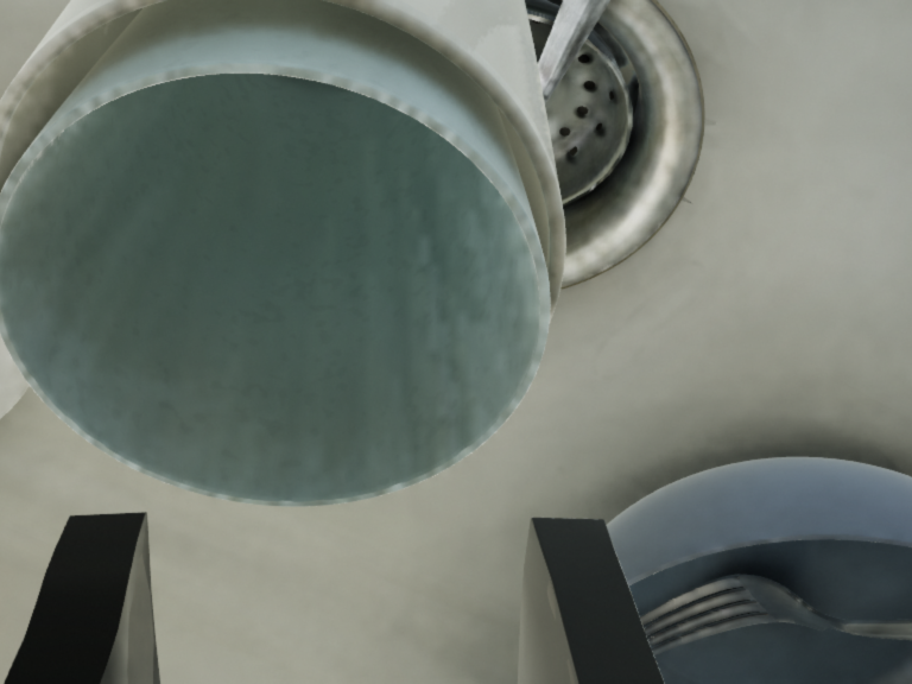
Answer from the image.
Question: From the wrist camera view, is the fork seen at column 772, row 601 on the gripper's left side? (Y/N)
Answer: N.

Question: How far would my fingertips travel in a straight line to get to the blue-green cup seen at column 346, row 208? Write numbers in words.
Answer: One hundred sixty-three millimetres.

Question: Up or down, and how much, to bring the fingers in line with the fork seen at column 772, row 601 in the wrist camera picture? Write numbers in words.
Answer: Down one hundred eighty-one millimetres.

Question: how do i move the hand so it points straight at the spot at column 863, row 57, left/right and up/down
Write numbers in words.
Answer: Right one hundred thirty-nine millimetres and up one millimetre.

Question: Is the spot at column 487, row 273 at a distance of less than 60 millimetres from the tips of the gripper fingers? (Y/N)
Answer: N.

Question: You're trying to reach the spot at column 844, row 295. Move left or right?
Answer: Right.

